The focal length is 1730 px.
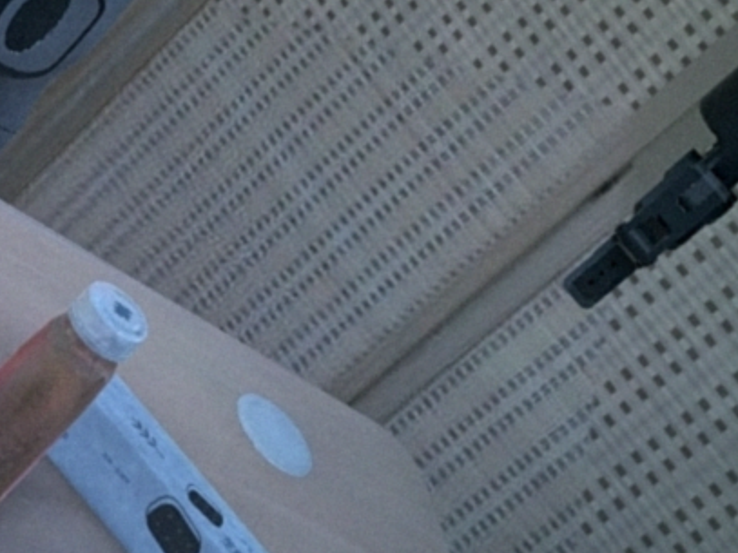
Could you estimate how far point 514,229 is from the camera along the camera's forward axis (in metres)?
1.565

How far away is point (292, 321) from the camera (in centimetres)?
168.9

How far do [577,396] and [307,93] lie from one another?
430mm

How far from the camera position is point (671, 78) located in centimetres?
151.2

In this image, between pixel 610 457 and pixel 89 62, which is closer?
pixel 610 457

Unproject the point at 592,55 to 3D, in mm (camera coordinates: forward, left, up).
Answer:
(1561, -200, 199)

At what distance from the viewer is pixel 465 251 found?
5.232 ft

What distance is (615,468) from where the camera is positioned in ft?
4.982

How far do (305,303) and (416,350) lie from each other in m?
0.142

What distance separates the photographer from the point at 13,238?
119.0 cm

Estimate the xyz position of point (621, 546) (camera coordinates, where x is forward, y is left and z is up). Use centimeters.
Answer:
(151.5, -22.0, -23.6)

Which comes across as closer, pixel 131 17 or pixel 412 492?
pixel 412 492

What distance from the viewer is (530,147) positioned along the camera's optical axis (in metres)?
1.578

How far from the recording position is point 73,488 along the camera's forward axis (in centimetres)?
103.7

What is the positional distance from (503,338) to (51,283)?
0.512 meters

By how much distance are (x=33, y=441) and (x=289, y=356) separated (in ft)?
2.626

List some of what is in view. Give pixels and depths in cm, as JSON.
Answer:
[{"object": "brown bottle", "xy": [58, 381], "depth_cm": 87.3}, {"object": "white cookie box", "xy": [126, 485], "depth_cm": 102.8}]

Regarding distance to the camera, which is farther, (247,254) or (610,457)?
(247,254)
